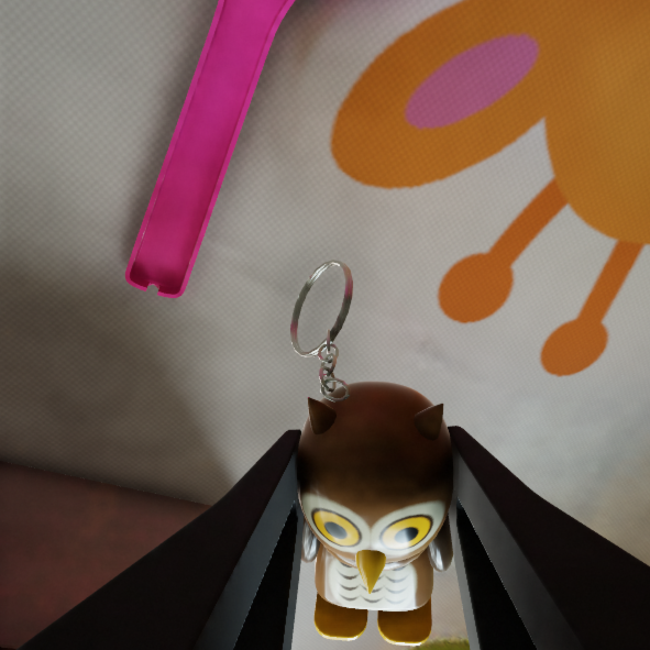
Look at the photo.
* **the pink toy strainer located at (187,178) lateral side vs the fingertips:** left
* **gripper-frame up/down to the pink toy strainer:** 1.9 inches up
